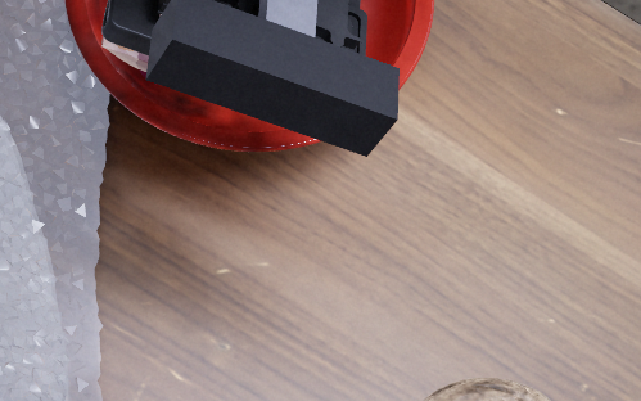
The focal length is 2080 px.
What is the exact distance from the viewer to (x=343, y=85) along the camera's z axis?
0.763m

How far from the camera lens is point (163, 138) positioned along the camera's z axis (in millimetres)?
952

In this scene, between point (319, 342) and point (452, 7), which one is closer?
point (319, 342)

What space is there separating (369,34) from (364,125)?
20.5 cm

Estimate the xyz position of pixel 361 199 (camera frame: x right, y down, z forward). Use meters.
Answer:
(0.019, 0.000, 0.947)

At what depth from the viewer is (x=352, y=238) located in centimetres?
93.9

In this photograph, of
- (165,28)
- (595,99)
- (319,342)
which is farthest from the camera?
(595,99)

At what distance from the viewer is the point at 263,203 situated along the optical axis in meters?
0.942

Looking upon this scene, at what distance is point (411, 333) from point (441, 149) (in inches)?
3.65

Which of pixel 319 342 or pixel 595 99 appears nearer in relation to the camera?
pixel 319 342

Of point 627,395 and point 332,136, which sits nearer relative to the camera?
point 332,136

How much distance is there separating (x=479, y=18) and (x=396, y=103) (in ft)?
0.769

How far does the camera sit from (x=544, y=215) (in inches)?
37.49

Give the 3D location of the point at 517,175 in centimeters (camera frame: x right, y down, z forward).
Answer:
(9.1, -1.2, 96.0)

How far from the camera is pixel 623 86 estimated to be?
985 millimetres

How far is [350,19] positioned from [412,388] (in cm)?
16.8

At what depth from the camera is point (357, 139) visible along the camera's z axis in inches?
30.54

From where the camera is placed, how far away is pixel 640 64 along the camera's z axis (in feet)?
3.249

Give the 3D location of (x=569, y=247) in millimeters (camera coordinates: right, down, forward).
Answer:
(113, 21, 946)

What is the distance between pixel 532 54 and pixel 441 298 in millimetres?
135

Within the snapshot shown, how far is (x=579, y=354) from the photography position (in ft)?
3.034

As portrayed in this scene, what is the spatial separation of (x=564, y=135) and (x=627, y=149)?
3.0 cm

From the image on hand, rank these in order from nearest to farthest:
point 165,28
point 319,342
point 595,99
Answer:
point 165,28
point 319,342
point 595,99
